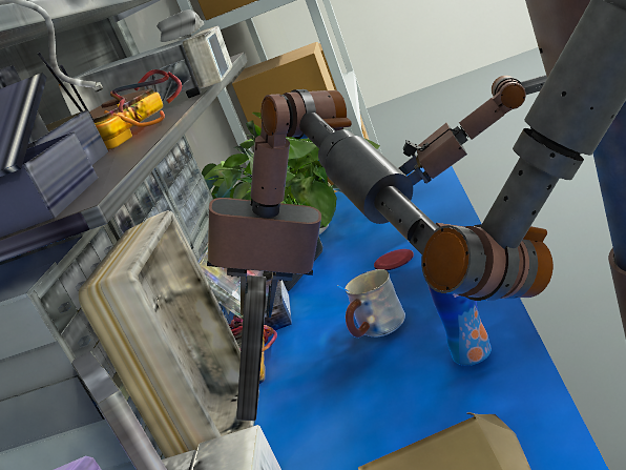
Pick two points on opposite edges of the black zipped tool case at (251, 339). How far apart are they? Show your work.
True span: about 21.6 cm
Edges: (246, 420), (256, 275)
Apparent span = sqrt((256 - 246)^2 + (420 - 275)^2) = 145 px
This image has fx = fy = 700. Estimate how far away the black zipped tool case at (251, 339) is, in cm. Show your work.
Depth = focal length * true span / apparent span = 700 * 21.6 / 145 = 104.3 cm
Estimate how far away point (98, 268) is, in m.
0.938
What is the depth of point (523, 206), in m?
0.628
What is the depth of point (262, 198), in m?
0.894
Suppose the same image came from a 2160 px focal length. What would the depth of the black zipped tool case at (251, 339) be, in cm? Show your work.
Depth = focal length * true span / apparent span = 2160 * 21.6 / 145 = 321.8 cm
